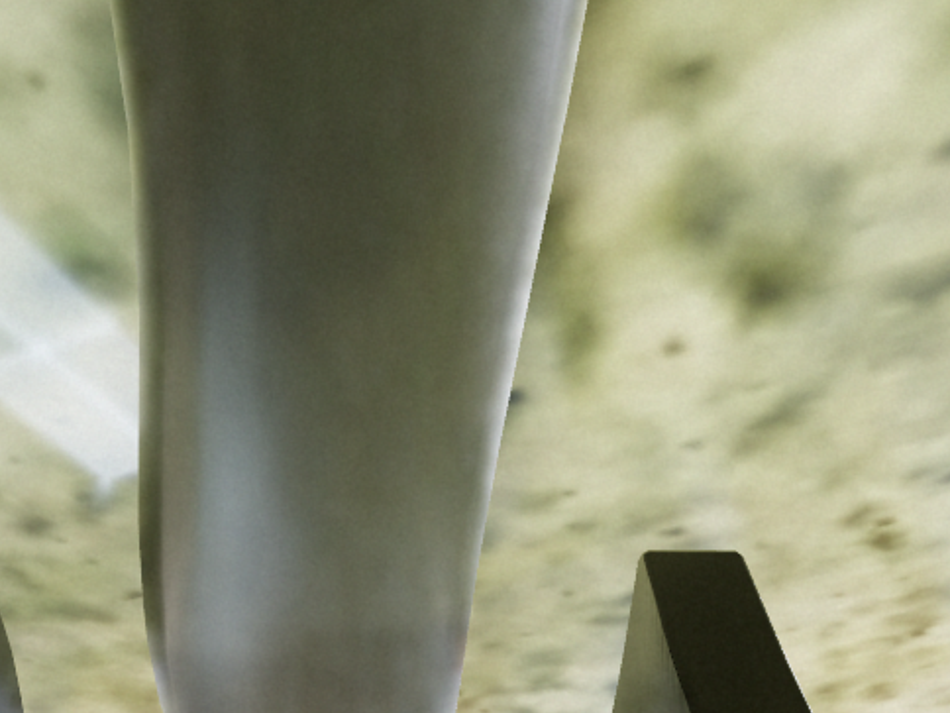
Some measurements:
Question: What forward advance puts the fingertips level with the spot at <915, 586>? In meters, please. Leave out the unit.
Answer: 0.013

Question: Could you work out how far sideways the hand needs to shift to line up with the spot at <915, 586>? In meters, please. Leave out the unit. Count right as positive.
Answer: 0.056

